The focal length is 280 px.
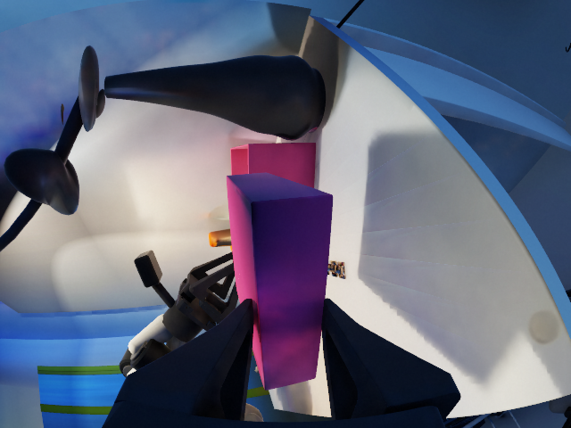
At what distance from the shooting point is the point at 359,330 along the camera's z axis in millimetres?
82

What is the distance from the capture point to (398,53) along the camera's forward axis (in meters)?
0.32

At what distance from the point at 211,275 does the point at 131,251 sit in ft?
0.91

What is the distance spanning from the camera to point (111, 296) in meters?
0.64

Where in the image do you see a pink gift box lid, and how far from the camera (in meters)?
[276,265], 0.104 meters

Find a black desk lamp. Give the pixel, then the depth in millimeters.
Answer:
(264,86), 218 millimeters

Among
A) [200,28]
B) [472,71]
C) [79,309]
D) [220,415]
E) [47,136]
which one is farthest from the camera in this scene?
[79,309]

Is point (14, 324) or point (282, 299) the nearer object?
point (282, 299)

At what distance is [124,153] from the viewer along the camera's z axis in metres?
0.33

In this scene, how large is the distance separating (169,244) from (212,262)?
17.3 cm

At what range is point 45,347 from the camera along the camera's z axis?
0.88m

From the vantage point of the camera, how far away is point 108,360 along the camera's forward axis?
95.8 centimetres

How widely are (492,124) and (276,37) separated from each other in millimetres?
305

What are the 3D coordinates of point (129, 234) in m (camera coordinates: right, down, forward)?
(-0.290, 0.039, 0.464)

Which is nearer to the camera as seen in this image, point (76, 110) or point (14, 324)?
point (76, 110)

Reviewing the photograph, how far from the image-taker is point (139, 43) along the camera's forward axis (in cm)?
22.3

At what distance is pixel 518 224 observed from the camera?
0.328ft

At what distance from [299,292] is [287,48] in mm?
280

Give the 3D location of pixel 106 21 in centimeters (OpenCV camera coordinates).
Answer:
(-17.7, -19.0, 19.0)
